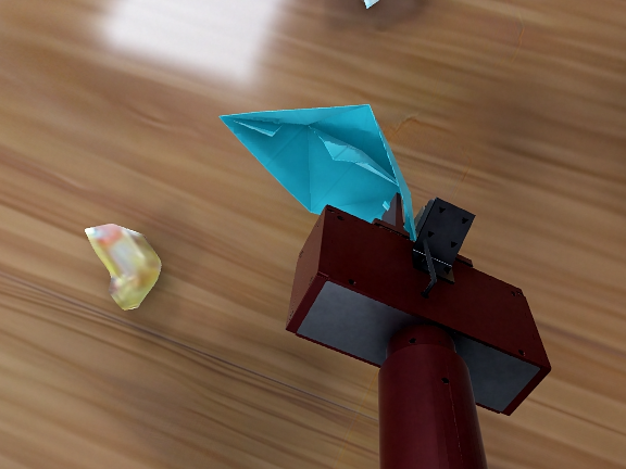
- Compute the norm of the vector from point column 188, row 184 to the small pale yellow wrapper near column 139, row 274.
- 106 mm
- distance camera point column 471, row 426
- 259 mm
- Is the separation between point column 188, row 184 and the camera under 300 mm? Yes or no?
- no
- Work out how far point column 459, row 7 is from point column 602, row 92.
- 166 mm
- How far away does point column 459, row 7 sit from the point where this was shot?
- 611 mm
